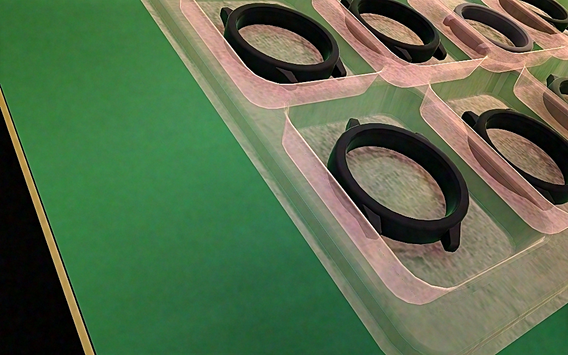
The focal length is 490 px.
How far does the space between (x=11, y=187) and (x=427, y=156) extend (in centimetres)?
51.3

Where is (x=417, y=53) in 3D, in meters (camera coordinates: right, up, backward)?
(0.066, 0.061, -0.243)

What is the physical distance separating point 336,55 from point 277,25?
0.124 feet

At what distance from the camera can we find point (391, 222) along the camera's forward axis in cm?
15.4

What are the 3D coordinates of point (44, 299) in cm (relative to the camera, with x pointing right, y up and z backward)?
(-23.3, -11.8, -48.0)

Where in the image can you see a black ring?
[450,175]

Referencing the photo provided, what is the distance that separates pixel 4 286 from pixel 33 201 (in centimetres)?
39.4

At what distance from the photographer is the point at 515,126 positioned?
0.227m

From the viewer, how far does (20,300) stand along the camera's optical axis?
47.3 cm

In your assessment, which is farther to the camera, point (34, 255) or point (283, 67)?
point (34, 255)

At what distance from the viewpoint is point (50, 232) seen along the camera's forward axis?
131 mm

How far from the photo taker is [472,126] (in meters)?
0.213

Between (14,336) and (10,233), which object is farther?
(10,233)

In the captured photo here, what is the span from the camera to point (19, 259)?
499 millimetres

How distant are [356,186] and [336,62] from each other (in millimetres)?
73

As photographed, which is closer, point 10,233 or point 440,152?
point 440,152

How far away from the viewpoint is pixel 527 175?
0.192 meters

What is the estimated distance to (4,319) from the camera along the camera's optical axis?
0.456 m
